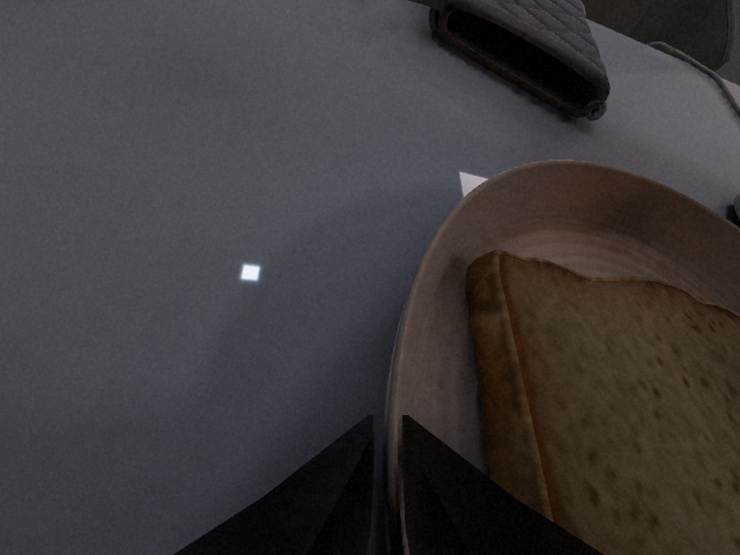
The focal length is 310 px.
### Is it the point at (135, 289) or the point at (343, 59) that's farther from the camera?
The point at (343, 59).

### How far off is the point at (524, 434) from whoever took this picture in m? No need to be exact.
0.07 meters.

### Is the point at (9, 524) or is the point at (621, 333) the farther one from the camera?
The point at (621, 333).

